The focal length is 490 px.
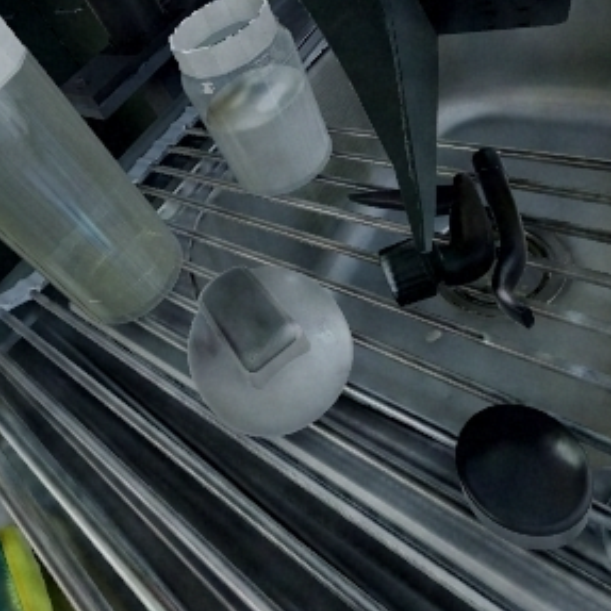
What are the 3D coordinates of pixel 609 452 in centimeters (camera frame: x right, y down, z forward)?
(9.2, 4.1, 17.9)

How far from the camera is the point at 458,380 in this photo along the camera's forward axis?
0.20 meters

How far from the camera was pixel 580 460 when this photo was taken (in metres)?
0.16

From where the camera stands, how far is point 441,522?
0.618ft

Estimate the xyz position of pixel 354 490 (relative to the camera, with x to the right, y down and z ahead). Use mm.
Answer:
(15, 63, 203)

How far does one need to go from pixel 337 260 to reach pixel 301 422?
0.29 metres

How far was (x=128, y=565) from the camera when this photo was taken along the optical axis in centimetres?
18.2

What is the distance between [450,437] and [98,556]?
0.15 meters

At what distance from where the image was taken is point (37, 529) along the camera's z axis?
20.4 centimetres

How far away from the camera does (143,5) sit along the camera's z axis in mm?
414

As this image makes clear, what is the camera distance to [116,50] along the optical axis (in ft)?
1.48

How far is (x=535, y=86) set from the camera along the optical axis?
1.624ft

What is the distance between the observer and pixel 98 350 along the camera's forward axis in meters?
0.28

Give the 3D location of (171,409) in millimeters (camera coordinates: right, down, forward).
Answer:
(-69, 45, 249)
